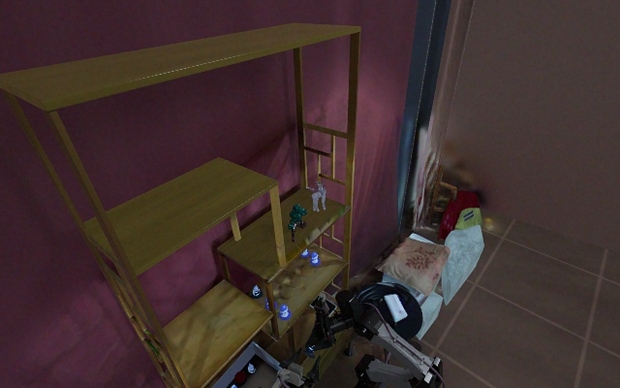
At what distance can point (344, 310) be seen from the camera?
42.82 inches

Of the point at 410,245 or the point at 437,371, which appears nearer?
the point at 437,371

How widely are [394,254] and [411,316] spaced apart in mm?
470

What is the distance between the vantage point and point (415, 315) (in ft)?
5.348

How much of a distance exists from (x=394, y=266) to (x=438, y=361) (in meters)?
0.991

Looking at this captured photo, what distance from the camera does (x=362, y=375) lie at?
1.178 metres

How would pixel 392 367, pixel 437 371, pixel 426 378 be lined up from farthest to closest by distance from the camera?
pixel 392 367, pixel 437 371, pixel 426 378

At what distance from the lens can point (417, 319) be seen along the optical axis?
160.9 centimetres

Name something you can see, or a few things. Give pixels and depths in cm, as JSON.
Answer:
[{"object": "deer figurine", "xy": [315, 201], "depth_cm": 120.0}, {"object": "teal figurine", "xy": [296, 210], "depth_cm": 106.6}, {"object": "flat white box", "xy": [394, 305], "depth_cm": 165.3}]

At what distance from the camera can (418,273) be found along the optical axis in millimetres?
1893

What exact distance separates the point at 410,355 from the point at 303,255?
61.2 cm

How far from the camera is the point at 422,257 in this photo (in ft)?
6.538

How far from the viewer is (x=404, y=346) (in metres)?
0.996

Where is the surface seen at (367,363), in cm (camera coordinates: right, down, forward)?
(21.4, 62.8, 118.6)

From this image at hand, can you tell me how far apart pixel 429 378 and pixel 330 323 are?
0.339 m

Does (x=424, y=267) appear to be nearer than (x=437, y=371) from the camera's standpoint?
No

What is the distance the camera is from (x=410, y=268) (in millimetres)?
1925

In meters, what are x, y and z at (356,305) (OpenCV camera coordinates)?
(0.159, 0.376, 1.082)
